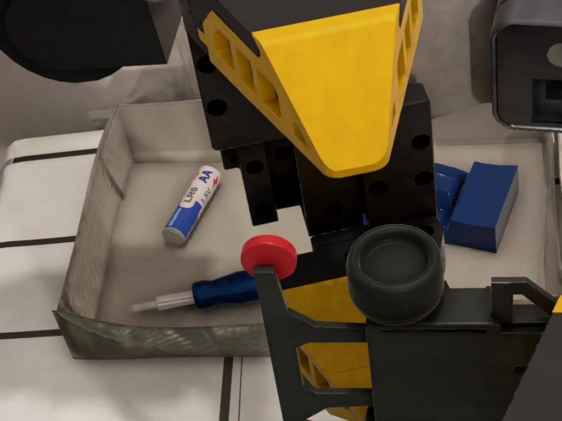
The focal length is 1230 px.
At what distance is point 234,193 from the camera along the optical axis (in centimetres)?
66.3

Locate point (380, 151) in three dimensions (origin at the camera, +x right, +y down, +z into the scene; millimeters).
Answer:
(23, -14, 287)

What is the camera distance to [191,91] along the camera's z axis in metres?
0.76

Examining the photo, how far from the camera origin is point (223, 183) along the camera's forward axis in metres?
0.67

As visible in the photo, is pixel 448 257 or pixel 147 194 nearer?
pixel 448 257

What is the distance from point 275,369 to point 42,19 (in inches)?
7.10

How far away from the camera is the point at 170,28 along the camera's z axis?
1.473 ft

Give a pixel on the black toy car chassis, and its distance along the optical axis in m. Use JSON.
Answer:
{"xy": [439, 351], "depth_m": 0.301}

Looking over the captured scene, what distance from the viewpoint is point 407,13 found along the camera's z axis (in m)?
0.30

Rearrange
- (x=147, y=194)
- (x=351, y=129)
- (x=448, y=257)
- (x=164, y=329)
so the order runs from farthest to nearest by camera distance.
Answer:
(x=147, y=194) → (x=448, y=257) → (x=164, y=329) → (x=351, y=129)

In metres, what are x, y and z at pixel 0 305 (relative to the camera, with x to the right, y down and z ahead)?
(-0.144, 0.049, 0.635)

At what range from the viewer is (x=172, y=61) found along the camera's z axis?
2.431 ft

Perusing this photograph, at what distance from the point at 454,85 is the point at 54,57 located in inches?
5.79

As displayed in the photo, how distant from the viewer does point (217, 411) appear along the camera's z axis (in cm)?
56.7

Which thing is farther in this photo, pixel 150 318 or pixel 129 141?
pixel 129 141

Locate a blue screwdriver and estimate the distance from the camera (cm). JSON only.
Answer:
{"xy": [230, 284], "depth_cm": 59.9}

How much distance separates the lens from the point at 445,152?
2.170 feet

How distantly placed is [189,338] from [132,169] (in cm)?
15.1

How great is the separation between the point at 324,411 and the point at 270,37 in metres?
0.30
